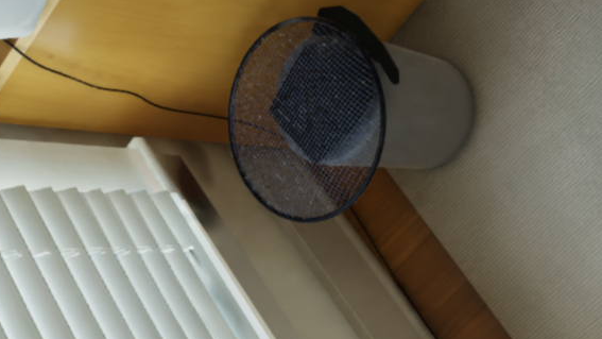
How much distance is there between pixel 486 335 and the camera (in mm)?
1661

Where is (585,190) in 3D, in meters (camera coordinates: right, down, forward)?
(0.482, 0.036, 1.552)

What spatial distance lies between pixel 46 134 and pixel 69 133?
0.05 metres

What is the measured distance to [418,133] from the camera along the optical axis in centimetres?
155.7

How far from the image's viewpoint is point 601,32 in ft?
5.07

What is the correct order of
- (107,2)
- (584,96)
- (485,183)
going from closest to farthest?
(107,2), (584,96), (485,183)

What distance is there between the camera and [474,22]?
1695 millimetres

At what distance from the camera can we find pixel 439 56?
1739mm

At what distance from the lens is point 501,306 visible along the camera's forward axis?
5.382ft

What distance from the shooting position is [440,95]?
159.0 cm

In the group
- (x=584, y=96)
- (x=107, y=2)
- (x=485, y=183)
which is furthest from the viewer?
(x=485, y=183)

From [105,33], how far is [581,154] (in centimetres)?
80.5

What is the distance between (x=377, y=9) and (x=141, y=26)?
0.49m

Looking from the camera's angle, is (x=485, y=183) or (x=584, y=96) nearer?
(x=584, y=96)

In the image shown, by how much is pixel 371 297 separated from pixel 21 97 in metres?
0.72

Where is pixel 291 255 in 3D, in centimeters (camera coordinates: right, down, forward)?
(-1.7, 15.6, 169.3)

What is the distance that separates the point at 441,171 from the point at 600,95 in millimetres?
331

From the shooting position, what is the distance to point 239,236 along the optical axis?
1.63 m

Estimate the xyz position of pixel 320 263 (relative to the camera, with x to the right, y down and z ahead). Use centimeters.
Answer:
(3.5, 17.0, 169.2)

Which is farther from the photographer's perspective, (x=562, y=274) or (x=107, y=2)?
(x=562, y=274)

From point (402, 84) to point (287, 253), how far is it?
0.40 metres

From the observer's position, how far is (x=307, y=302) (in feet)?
5.29
